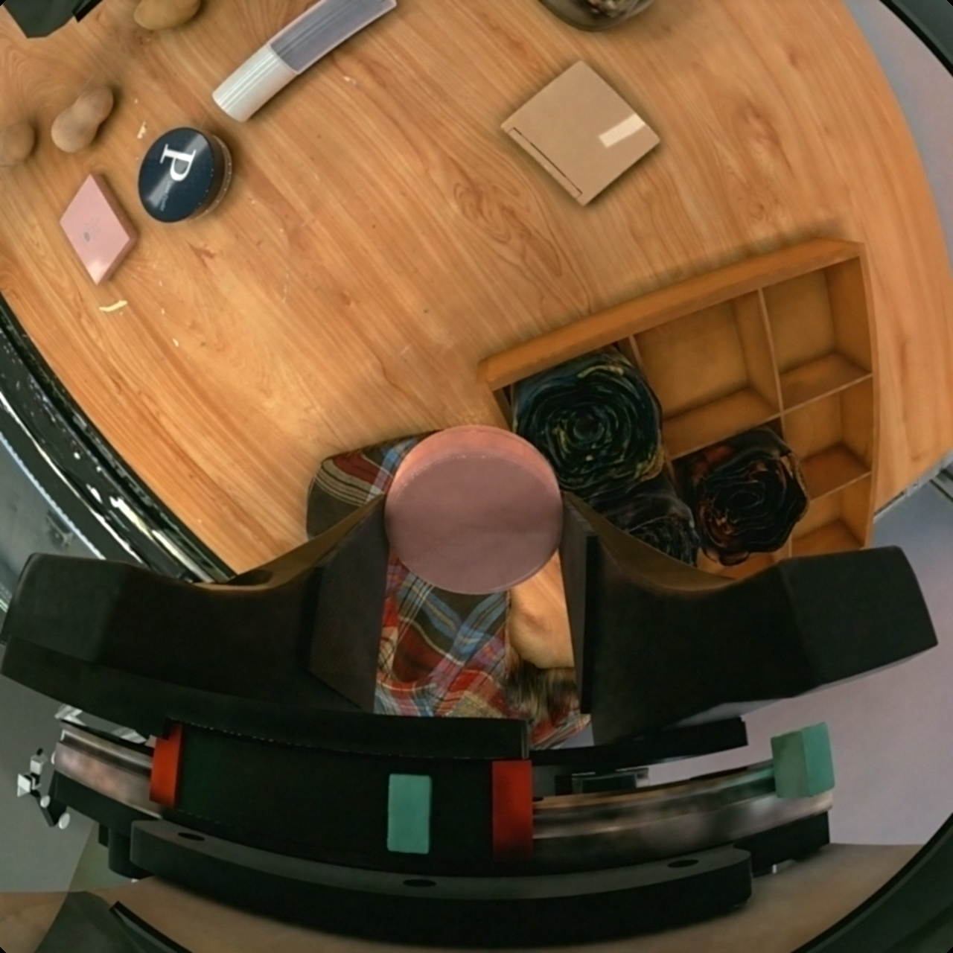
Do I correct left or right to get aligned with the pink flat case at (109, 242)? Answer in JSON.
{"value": "left"}

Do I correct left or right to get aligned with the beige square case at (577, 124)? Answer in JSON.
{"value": "right"}

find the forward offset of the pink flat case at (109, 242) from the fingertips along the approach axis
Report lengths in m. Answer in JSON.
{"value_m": 0.19}

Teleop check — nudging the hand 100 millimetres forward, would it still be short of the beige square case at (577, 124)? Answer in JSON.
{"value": true}

